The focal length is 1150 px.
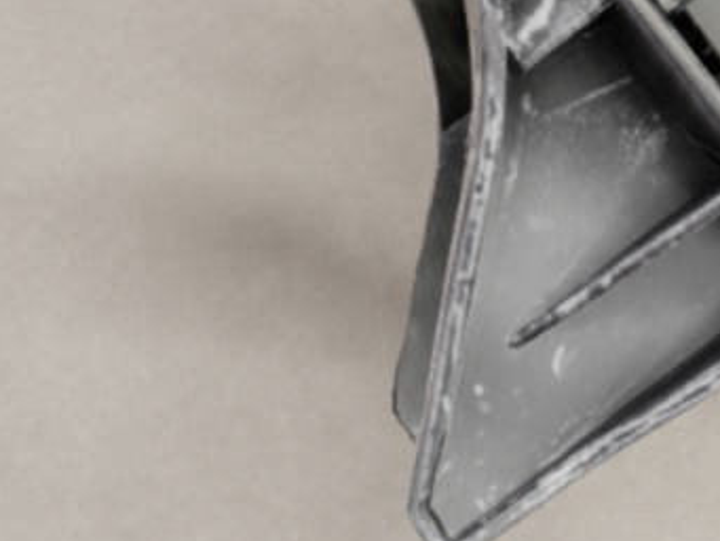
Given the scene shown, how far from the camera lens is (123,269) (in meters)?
0.38

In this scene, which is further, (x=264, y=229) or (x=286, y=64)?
(x=286, y=64)

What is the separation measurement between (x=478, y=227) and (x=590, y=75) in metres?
0.03

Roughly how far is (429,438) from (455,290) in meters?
0.03

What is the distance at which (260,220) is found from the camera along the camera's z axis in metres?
0.39

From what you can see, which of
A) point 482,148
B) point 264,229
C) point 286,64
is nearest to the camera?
point 482,148

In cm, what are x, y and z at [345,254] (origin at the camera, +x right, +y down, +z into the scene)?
(-0.5, -0.5, 38.2)

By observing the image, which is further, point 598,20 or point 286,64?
point 286,64

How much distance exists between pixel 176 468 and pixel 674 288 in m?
0.20

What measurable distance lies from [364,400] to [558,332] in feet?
0.58

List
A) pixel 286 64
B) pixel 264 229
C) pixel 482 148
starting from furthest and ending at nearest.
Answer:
1. pixel 286 64
2. pixel 264 229
3. pixel 482 148

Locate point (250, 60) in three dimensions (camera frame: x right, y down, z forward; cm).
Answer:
(-3.9, -7.5, 41.6)

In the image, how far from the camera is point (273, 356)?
365 millimetres

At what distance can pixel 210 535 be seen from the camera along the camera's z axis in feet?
1.11

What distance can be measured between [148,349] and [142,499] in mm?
48

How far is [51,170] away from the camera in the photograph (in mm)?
394

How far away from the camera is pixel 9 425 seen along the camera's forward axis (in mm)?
354

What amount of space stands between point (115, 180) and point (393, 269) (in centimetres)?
9.8

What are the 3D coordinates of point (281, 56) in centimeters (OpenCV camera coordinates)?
(-2.8, -7.7, 41.7)

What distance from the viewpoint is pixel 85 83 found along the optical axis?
0.41 m

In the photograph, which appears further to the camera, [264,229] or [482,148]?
[264,229]

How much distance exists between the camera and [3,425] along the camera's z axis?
354mm

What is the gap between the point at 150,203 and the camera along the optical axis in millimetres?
389
